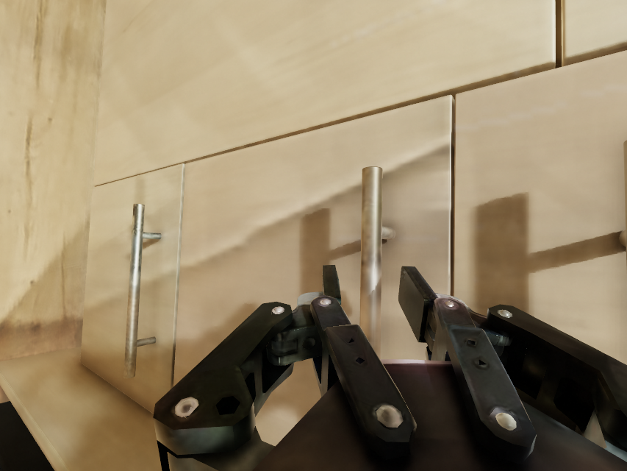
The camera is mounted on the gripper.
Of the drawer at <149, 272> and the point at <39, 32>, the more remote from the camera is the point at <39, 32>.
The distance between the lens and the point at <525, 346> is 12 centimeters.
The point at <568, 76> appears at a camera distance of 16 centimeters.
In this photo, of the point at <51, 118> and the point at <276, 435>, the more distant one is the point at <51, 118>.
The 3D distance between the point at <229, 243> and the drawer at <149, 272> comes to 16 centimeters.
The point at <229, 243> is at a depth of 31 centimeters.
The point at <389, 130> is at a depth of 21 centimeters.
